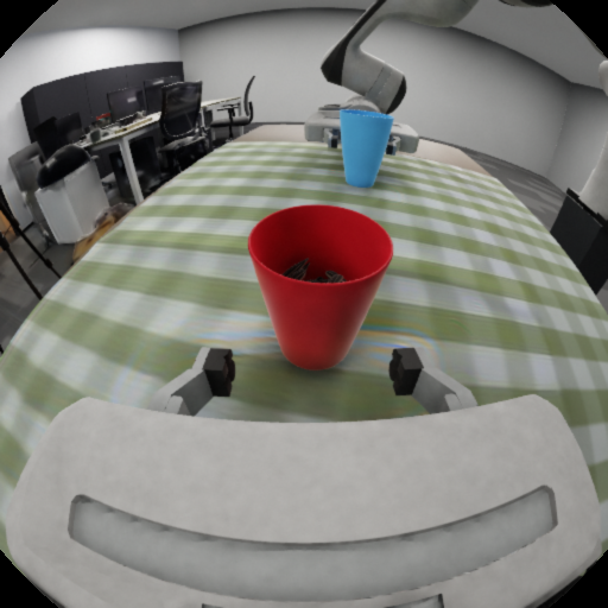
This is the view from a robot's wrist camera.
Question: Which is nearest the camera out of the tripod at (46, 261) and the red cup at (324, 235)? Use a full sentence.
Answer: Looking at the tripod at (46, 261) and the red cup at (324, 235), the camera sits closer to the red cup.

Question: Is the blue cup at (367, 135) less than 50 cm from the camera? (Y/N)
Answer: Y

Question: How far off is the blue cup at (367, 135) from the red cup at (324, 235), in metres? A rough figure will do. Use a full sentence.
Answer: Between the red cup at (324, 235) and the blue cup at (367, 135), the distance is 0.24 m.

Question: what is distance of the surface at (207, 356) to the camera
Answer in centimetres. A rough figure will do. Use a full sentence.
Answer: Looking through the camera, the surface at (207, 356) is about 12 cm away.

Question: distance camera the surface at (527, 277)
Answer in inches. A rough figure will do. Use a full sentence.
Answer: Relative to the camera, the surface at (527, 277) sits at a depth of 9 in.

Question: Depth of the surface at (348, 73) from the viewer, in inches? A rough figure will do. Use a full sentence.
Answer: The surface at (348, 73) has a depth from the camera of 15 in.

